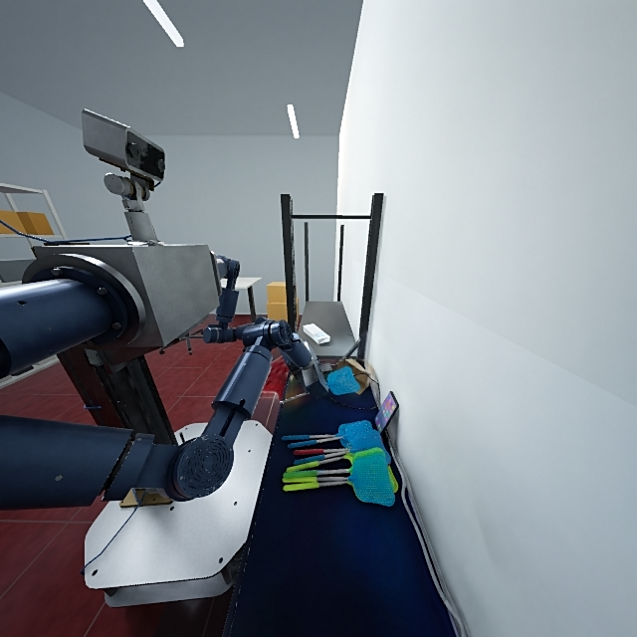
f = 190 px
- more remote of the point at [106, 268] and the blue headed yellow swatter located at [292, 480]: The blue headed yellow swatter located at [292, 480]
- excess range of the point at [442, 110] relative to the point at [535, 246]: 180 mm
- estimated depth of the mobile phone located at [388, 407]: 647 mm
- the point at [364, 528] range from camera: 449 mm
